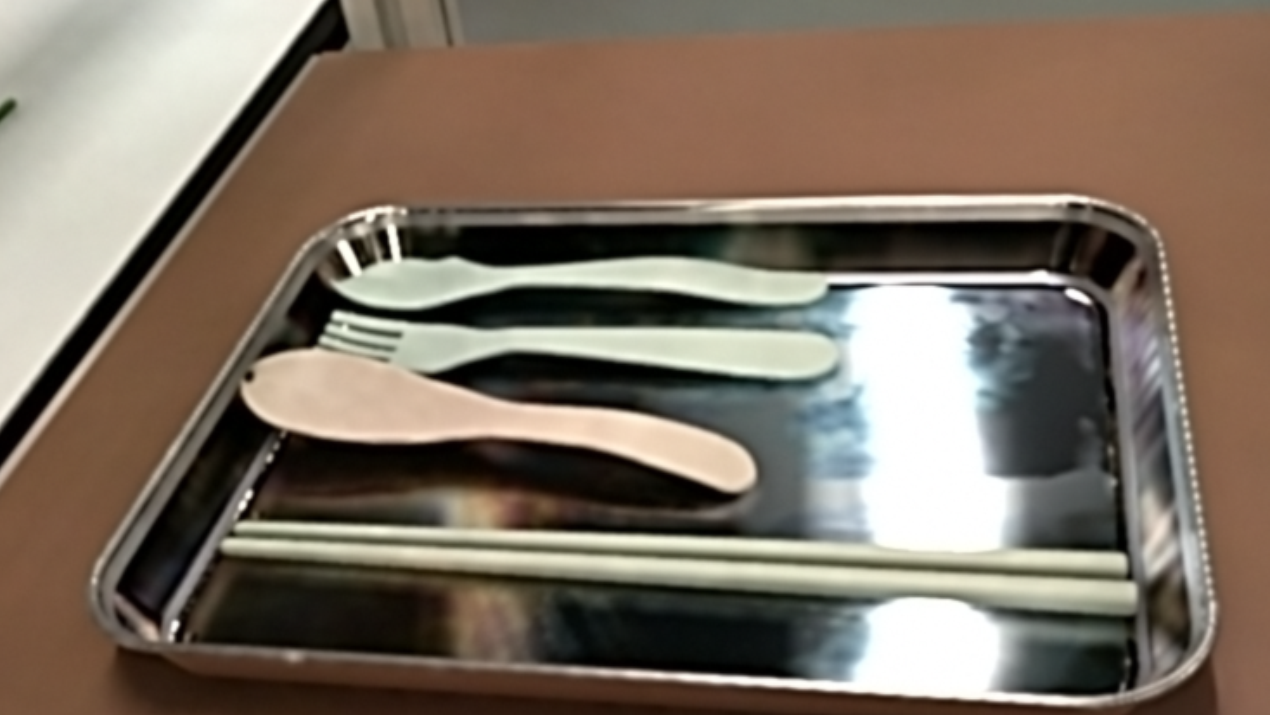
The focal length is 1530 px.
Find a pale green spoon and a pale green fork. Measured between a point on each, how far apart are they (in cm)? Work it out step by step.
Pale green spoon: at (447, 286), depth: about 48.2 cm
Pale green fork: at (417, 343), depth: about 45.9 cm
Gap in the image plane: about 2.1 cm
Depth gap = 48.2 - 45.9 = 2.3 cm
Total distance = sqrt(gap in the image plane^2 + depth gap^2) = sqrt(2.1^2 + 2.3^2) = 3.1 cm
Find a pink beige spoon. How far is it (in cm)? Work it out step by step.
Position in the image: (312, 407)
Edge pixels: (242, 382), (748, 454)
Apparent span = sqrt((748 - 242)^2 + (454 - 382)^2) = 511 px
Physical span: about 14.7 cm
Depth = focal length * physical span / apparent span = 1530 * 14.7 / 511 = 44.0 cm
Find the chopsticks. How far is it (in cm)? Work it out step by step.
Position in the image: (1092, 601)
Edge pixels: (227, 538), (1136, 599)
Apparent span = sqrt((1136 - 227)^2 + (599 - 538)^2) = 911 px
Physical span: about 22.2 cm
Depth = focal length * physical span / apparent span = 1530 * 22.2 / 911 = 37.3 cm
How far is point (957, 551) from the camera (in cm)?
35.5
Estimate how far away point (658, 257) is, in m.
0.473
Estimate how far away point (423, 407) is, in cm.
42.7
